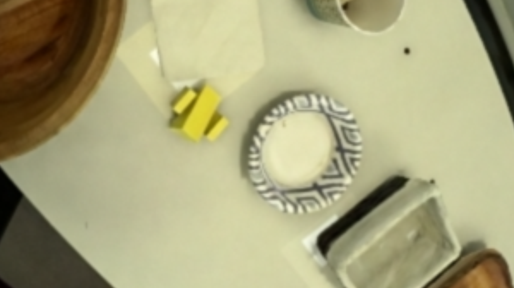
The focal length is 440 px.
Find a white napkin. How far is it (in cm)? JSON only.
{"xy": [192, 35], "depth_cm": 50.7}
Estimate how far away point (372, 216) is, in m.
0.521
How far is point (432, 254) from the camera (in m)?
0.548
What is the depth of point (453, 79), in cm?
58.1
